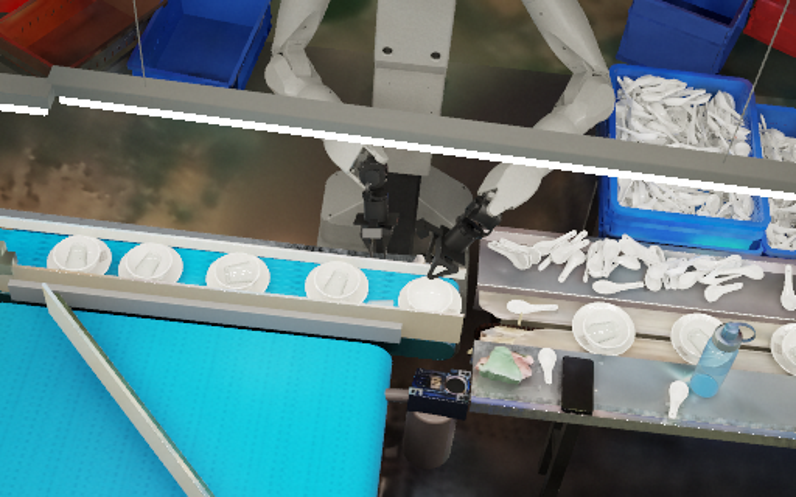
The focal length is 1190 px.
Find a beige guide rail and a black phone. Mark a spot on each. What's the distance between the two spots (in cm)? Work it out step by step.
Beige guide rail: at (439, 328), depth ~ 285.9 cm
Black phone: at (571, 398), depth ~ 280.8 cm
Gap across the image ~ 35.0 cm
Depth gap = 285.9 - 280.8 = 5.1 cm
Straight-line distance = sqrt(gap across the image**2 + depth gap**2) = sqrt(35.0**2 + 5.1**2) = 35.4 cm
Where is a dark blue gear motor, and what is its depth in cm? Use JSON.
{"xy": [432, 427], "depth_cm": 284.0}
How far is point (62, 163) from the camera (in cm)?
435.0
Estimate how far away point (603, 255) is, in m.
3.08
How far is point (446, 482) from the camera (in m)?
3.62
